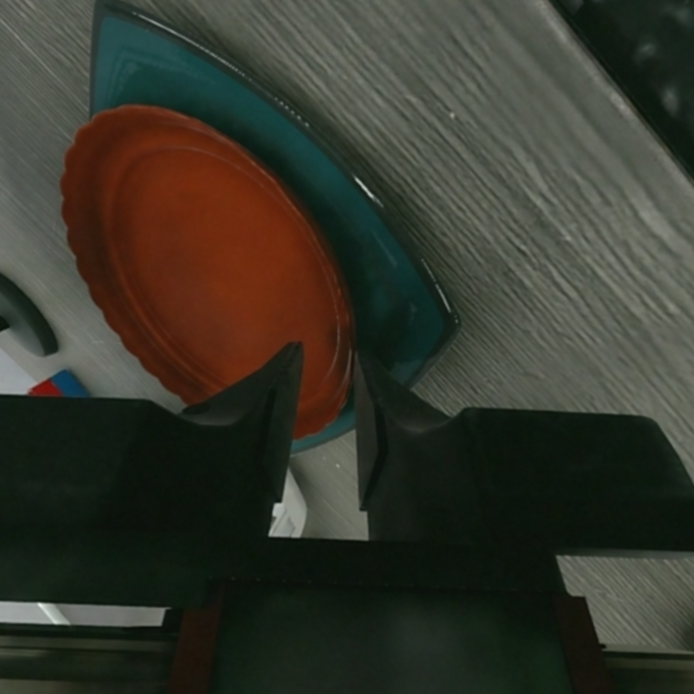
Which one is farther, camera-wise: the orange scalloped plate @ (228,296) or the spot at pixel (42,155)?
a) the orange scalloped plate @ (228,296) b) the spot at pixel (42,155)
b)
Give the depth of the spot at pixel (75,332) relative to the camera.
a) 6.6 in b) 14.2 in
b)
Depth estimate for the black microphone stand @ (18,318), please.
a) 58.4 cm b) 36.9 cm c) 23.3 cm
b)
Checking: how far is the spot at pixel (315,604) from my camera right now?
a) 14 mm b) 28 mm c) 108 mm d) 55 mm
b)
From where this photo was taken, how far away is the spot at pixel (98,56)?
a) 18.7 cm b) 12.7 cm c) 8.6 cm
b)
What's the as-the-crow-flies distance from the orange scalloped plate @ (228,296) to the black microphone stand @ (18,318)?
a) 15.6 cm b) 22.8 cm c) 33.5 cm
c)
